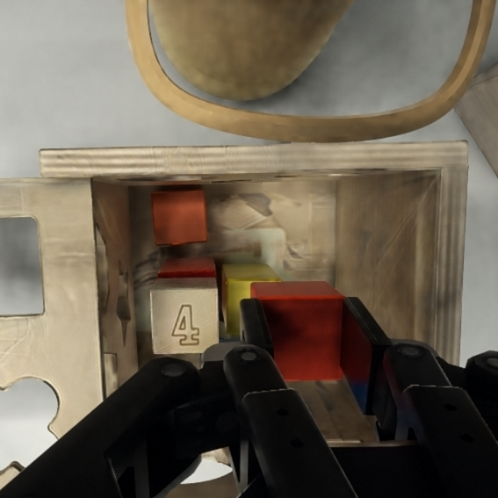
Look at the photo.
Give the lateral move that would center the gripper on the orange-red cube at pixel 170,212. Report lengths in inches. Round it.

left: 2 in

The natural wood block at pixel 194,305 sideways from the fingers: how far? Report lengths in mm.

left: 36 mm

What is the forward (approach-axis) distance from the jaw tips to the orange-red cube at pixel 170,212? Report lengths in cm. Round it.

about 11 cm

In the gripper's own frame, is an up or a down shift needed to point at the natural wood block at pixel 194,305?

down

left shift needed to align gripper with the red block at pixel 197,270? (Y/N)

Y

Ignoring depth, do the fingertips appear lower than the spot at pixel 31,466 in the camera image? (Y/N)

N

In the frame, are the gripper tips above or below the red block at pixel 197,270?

below

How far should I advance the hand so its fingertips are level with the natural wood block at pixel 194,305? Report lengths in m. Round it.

about 0.05 m

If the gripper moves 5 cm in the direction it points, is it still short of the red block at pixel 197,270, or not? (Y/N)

Y

